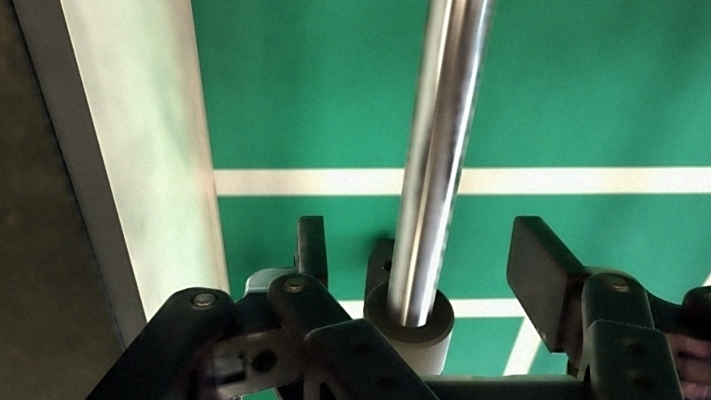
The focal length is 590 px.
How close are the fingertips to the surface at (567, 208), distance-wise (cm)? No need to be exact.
Approximately 14 centimetres.
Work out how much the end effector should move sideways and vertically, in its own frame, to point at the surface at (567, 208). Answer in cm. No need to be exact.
It's 9 centimetres to the right and 3 centimetres down in the gripper's frame.
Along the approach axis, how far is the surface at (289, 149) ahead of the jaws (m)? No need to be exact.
Looks like 0.09 metres.
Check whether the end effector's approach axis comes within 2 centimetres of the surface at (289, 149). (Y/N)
N.
